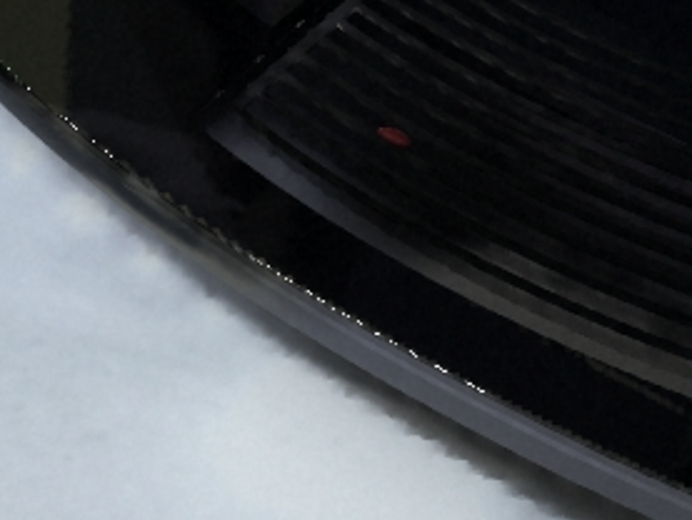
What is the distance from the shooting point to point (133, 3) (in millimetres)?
311

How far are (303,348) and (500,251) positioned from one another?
0.166 ft

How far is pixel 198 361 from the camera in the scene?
299 millimetres

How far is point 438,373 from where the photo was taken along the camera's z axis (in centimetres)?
25.0

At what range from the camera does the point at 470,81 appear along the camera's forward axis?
0.327 metres

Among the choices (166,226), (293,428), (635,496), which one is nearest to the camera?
(635,496)

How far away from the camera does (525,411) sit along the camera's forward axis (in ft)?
0.812

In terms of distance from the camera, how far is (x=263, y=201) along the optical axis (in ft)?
0.898

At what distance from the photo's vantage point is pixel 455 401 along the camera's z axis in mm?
249

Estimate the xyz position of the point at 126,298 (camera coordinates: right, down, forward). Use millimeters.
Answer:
(-49, 9, 307)

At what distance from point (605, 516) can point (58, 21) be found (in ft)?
0.524

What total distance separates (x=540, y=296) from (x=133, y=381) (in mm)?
89

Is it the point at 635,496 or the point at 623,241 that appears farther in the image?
the point at 623,241

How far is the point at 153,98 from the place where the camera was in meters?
0.290

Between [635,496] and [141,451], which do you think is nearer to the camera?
[635,496]

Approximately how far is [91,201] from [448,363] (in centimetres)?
11.3

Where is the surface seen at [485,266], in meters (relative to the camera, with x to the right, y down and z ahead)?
(0.027, 0.001, 0.270)

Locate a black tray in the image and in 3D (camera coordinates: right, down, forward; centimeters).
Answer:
(253,88), at (-2.0, -3.7, 29.6)
